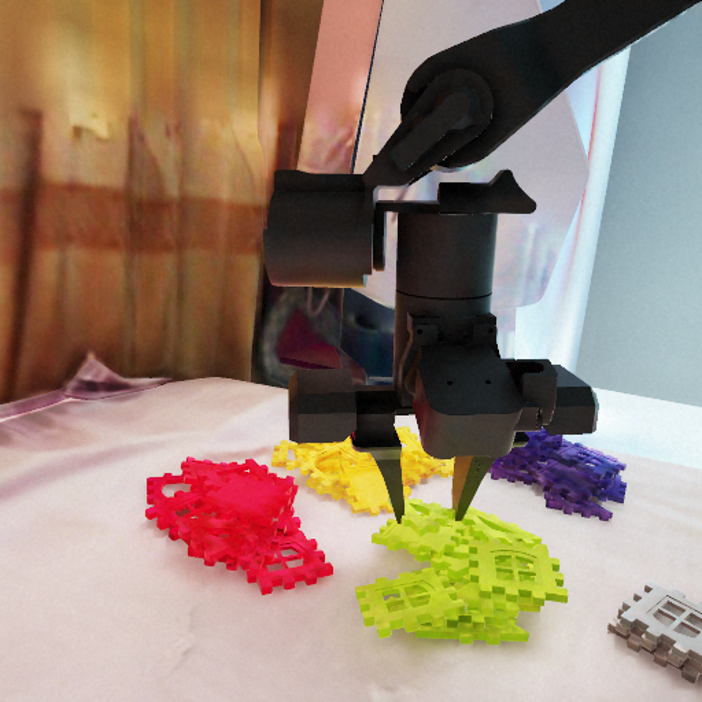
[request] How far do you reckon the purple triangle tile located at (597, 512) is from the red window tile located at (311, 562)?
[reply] 24.2 cm
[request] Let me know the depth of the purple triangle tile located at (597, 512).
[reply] 47.9 cm
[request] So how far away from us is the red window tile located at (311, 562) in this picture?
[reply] 38.5 cm
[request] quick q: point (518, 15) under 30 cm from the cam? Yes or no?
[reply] no
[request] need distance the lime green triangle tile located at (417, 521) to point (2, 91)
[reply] 54.4 cm
